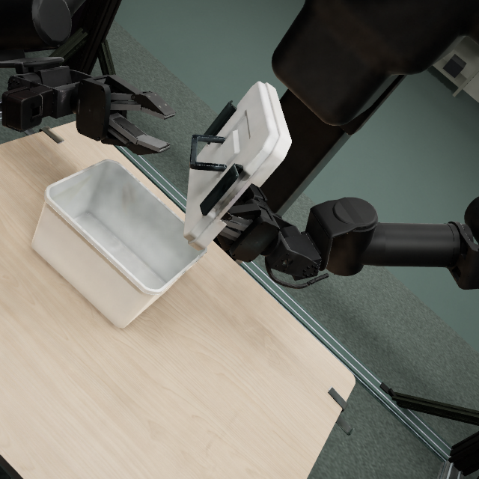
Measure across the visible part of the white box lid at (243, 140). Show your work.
Real span ~ 18.5 cm
Edges: (186, 206), (279, 101)
Span in pixels = sqrt((279 - 186)**2 + (206 - 101)**2) = 140 px
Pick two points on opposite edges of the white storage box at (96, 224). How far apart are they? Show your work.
Real span ~ 24.3 cm
Edges: (53, 183), (167, 290)
Span in pixels = sqrt((167 - 53)**2 + (290 - 183)**2) = 156 px
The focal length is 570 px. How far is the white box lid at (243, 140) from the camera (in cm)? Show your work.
Distance = focal length * real span / span in pixels = 570 * 18.5 / 140 = 75.3 cm
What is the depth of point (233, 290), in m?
1.12
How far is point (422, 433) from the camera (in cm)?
205.8
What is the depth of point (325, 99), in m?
0.94
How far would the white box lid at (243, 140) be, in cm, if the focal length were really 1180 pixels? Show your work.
Distance = focal length * real span / span in pixels = 1180 * 18.5 / 140 = 155.9 cm
